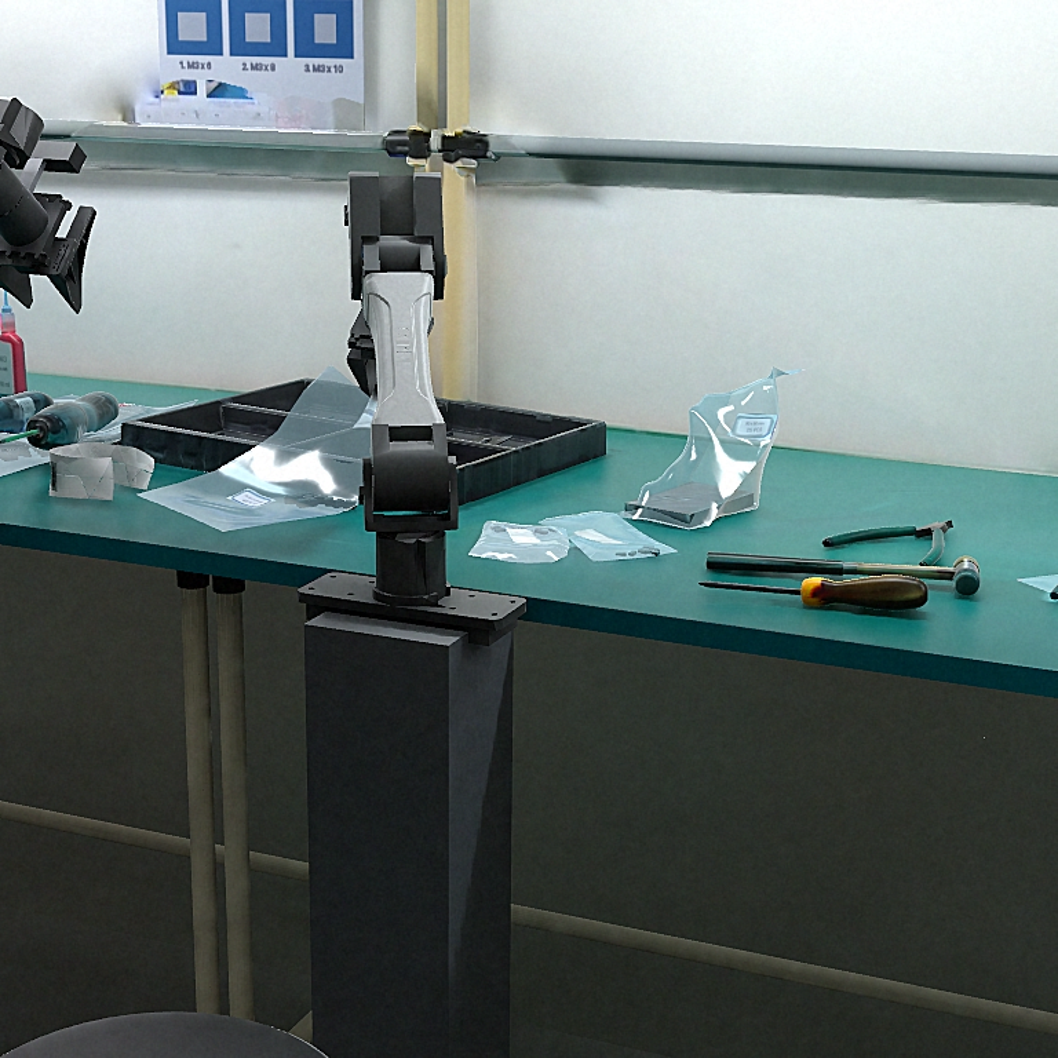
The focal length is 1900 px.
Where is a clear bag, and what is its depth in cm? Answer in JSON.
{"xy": [313, 448], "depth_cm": 210.1}
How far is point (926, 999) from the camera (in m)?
2.43
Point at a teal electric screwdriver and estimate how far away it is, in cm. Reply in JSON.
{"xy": [94, 405], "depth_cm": 234.5}
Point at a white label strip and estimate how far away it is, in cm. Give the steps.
Pixel: (79, 464)
Endpoints: (56, 471), (152, 471)
Apparent size = 152 - 56 = 96 px
True size ≈ 10.7 cm
Distance = focal length * true size / apparent size = 1900 * 10.7 / 96 = 211.8 cm
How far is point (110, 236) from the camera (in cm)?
267.7
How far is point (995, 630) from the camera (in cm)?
166.8
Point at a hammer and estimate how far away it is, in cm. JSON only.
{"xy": [967, 572], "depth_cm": 175.3}
